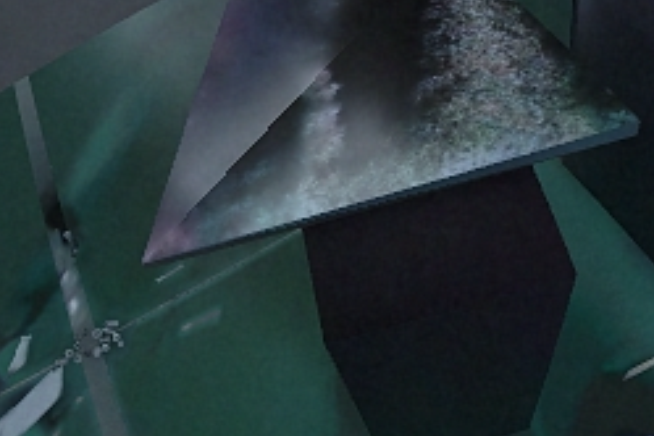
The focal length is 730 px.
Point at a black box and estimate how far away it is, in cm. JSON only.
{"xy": [432, 369], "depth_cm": 51.9}
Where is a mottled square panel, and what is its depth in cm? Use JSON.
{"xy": [379, 32], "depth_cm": 57.3}
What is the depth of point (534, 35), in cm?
52.2
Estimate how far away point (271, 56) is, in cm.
59.1
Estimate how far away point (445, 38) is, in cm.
54.8
